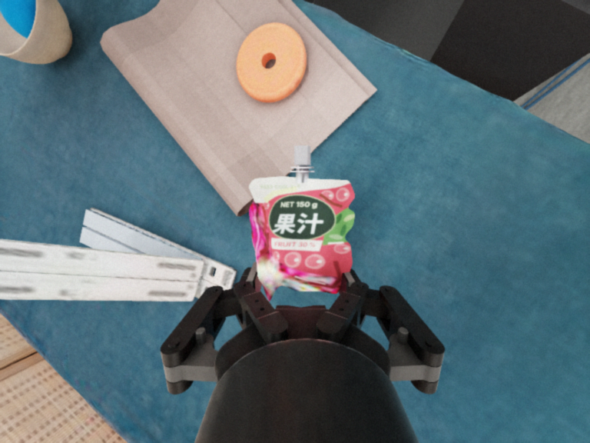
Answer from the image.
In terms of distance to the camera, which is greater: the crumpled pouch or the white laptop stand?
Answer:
white laptop stand
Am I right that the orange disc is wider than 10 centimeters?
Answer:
No
